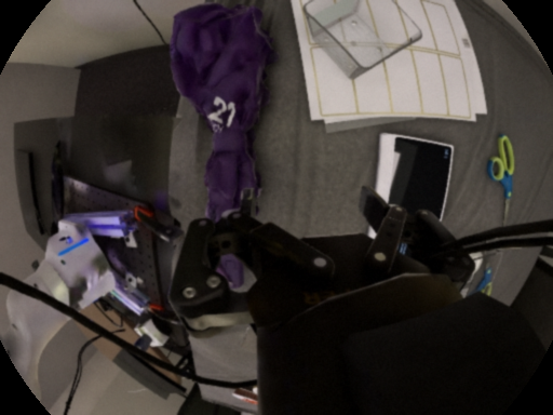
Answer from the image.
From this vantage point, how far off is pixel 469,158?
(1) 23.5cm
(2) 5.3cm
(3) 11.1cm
1
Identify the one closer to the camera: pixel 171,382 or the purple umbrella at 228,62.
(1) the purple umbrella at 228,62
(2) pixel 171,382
1
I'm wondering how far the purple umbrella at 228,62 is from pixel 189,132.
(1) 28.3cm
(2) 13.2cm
2
